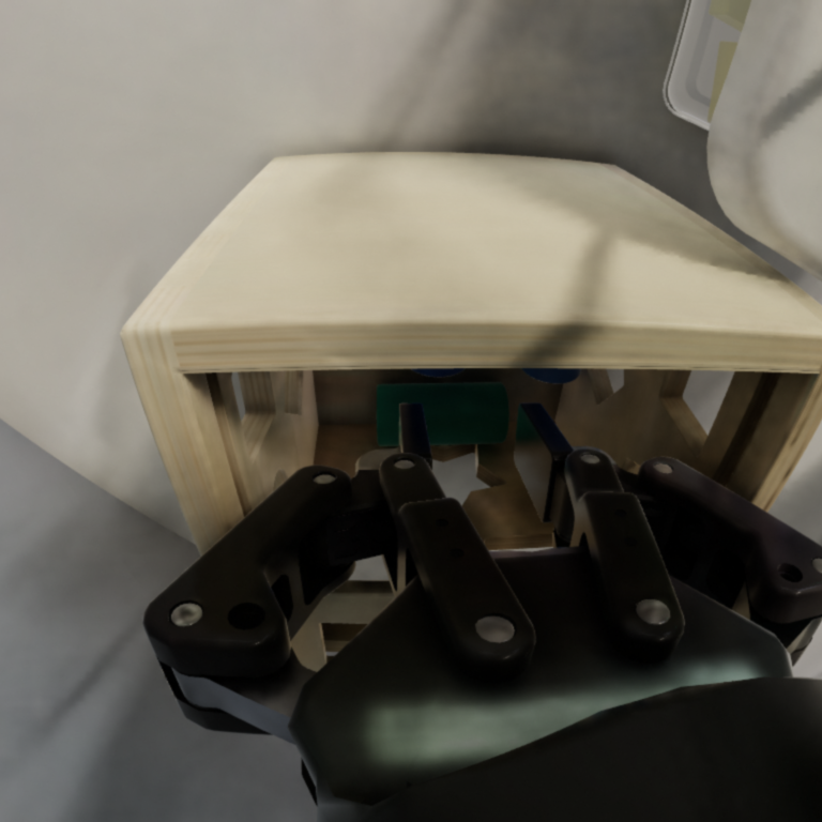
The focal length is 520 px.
point <493, 56> left-right relation to gripper	Right
sideways and up-down end effector shift to point <65, 649>	Left: 7.7 inches, down: 5.2 inches
point <46, 608> offset left or right of the fingertips	Left: 8.2 inches
